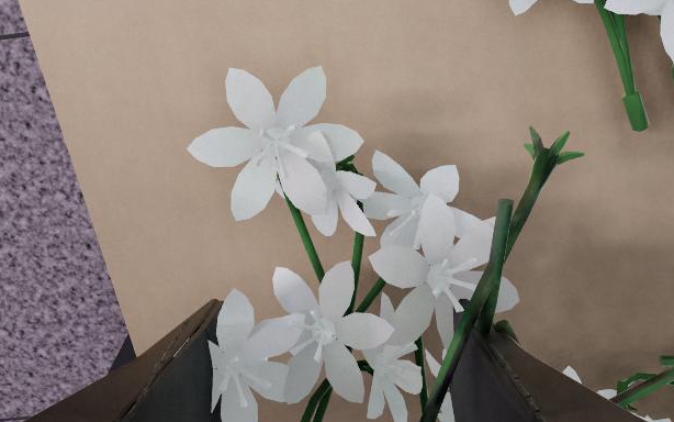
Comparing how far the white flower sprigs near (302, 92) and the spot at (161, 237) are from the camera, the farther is the spot at (161, 237).
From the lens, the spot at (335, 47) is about 169 mm away.
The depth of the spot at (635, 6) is 133 mm.
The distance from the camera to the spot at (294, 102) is 130 mm.
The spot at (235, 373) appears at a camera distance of 134 mm.
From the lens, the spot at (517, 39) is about 165 mm away.
